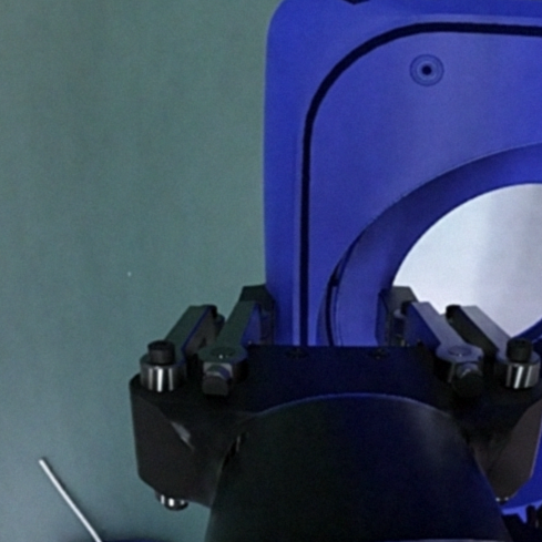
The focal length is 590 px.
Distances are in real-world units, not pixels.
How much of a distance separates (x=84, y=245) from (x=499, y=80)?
1.182 feet

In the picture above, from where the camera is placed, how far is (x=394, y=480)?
0.072m

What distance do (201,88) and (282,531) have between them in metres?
0.338

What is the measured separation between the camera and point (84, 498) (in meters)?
0.580

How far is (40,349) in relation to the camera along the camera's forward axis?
48.5 centimetres

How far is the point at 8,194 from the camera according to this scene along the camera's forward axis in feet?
1.367

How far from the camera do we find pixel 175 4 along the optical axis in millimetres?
341

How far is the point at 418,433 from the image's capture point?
0.085m

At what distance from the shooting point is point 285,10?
0.146m

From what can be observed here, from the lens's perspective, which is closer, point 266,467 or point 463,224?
point 266,467

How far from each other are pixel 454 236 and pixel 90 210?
0.847 ft

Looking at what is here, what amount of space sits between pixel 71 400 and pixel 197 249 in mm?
207

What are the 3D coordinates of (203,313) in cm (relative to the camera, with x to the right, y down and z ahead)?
(-1.8, 1.1, 15.3)

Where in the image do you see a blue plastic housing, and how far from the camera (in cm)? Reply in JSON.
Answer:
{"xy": [519, 83], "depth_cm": 13.0}

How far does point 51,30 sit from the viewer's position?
355mm

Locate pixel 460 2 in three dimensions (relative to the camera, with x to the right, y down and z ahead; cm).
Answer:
(4.7, -6.5, 12.7)
